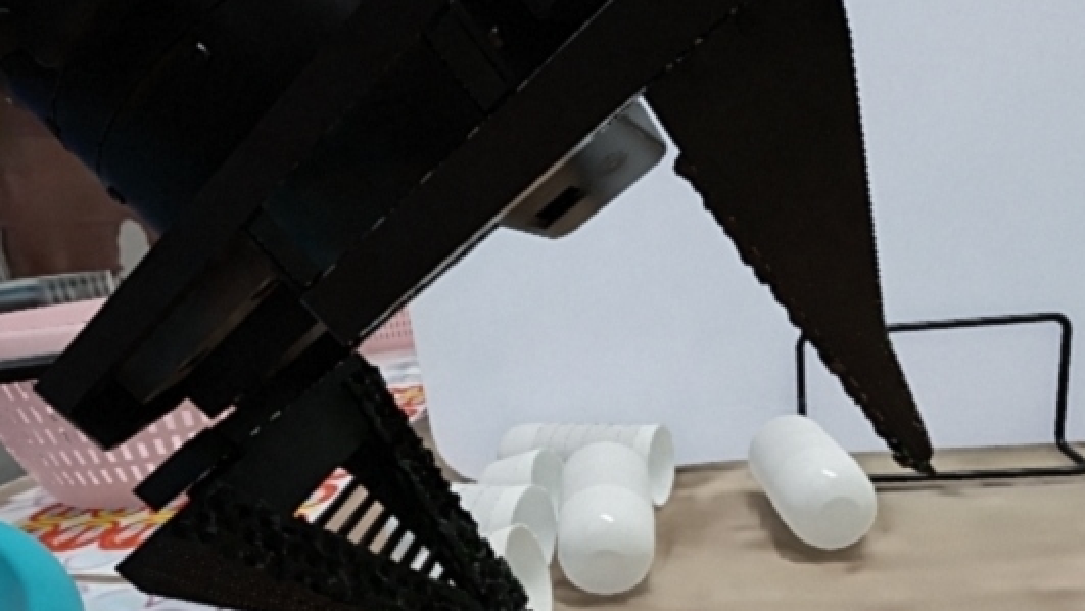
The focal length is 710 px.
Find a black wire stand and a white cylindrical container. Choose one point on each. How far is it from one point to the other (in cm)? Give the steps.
Black wire stand: at (916, 325), depth ~ 40.8 cm
White cylindrical container: at (846, 509), depth ~ 31.3 cm
Difference across the image ~ 11.6 cm
Depth difference = 40.8 - 31.3 = 9.5 cm
Distance = sqrt(difference across the image**2 + depth difference**2) = sqrt(11.6**2 + 9.5**2) = 15.0 cm
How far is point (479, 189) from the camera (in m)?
0.080
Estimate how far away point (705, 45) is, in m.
0.069
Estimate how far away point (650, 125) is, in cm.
18.0
